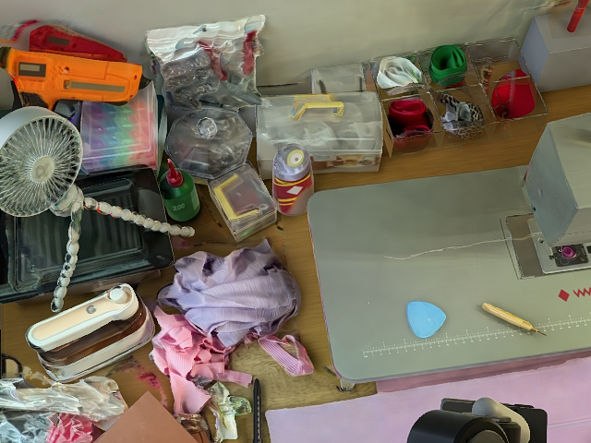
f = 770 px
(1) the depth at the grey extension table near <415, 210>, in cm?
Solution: 99.7 centimeters
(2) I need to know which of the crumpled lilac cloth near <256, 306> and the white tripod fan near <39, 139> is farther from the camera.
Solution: The crumpled lilac cloth
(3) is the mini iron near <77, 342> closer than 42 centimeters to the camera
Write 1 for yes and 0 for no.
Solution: 0
